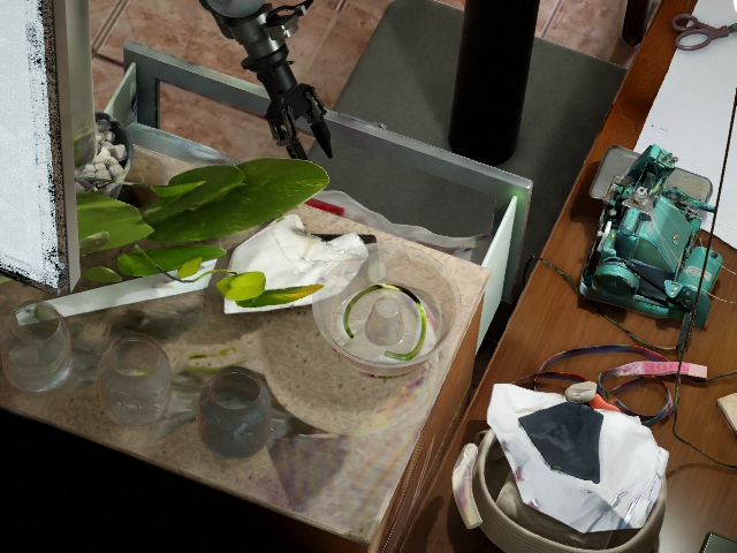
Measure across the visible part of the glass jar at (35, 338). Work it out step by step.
Real span ~ 14.2 cm
Endpoints: (33, 299), (39, 393)
Apparent span = sqrt((39 - 33)**2 + (393 - 299)**2) = 94 px
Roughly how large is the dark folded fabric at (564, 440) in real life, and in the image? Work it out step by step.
Real span ~ 10.2 cm
Endpoints: (529, 438), (598, 443)
Apparent span = sqrt((598 - 529)**2 + (443 - 438)**2) = 69 px
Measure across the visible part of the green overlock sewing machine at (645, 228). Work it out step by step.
Real span ~ 27.0 cm
Endpoints: (628, 309), (663, 148)
Apparent span = sqrt((663 - 628)**2 + (309 - 148)**2) = 165 px
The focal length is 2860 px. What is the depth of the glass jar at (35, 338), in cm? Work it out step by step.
Depth = focal length * real span / apparent span = 2860 * 14.2 / 94 = 432.0 cm
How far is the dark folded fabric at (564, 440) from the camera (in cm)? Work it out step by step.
Depth = focal length * real span / apparent span = 2860 * 10.2 / 69 = 422.8 cm
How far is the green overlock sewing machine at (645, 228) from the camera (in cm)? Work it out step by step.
Depth = focal length * real span / apparent span = 2860 * 27.0 / 165 = 468.0 cm
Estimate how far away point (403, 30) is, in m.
5.480
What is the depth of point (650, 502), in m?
4.230
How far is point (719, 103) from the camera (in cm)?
477.5
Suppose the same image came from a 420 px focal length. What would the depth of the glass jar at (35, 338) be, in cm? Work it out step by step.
Depth = focal length * real span / apparent span = 420 * 14.2 / 94 = 63.4 cm
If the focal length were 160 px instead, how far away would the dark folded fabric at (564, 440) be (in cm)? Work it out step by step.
Depth = focal length * real span / apparent span = 160 * 10.2 / 69 = 23.7 cm
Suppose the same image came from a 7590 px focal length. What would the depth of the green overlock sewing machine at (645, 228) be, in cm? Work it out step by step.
Depth = focal length * real span / apparent span = 7590 * 27.0 / 165 = 1242.0 cm
